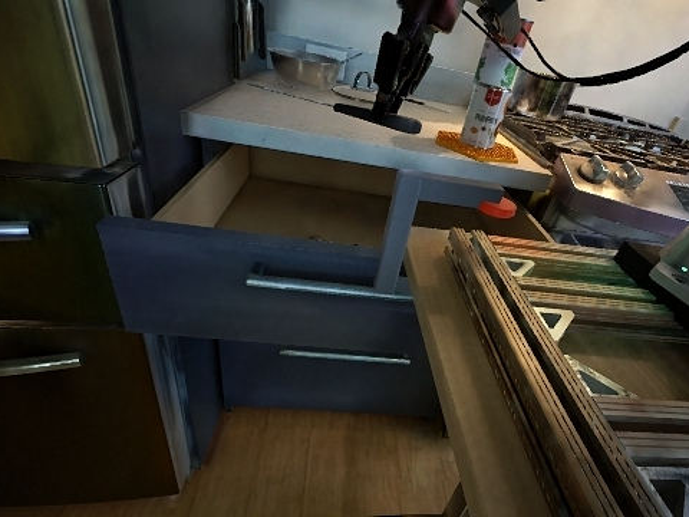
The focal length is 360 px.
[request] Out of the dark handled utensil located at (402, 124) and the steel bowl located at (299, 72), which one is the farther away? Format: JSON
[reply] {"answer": "steel bowl"}
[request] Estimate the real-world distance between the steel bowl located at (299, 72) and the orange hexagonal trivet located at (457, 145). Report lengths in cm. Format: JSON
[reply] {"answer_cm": 45.7}
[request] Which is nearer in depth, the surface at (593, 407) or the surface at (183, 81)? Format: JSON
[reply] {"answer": "surface at (593, 407)"}
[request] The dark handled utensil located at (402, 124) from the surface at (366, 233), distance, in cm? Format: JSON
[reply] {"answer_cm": 31.2}
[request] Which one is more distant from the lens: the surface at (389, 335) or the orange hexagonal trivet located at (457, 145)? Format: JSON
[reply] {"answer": "orange hexagonal trivet located at (457, 145)"}
